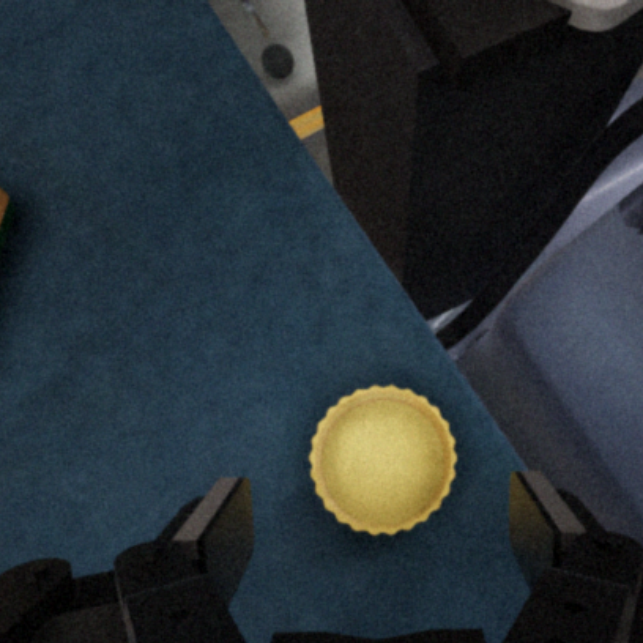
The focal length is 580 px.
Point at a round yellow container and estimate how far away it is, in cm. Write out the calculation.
Location: (371, 443)
Edge pixels: (310, 460), (457, 460)
Span in pixels = 457 - 310 = 147 px
Real span ≈ 4.6 cm
Distance from the camera = focal length × real span / span in pixels = 580 × 4.6 / 147 = 18.1 cm
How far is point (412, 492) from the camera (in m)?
0.192
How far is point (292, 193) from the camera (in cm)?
22.0
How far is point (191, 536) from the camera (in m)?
0.115
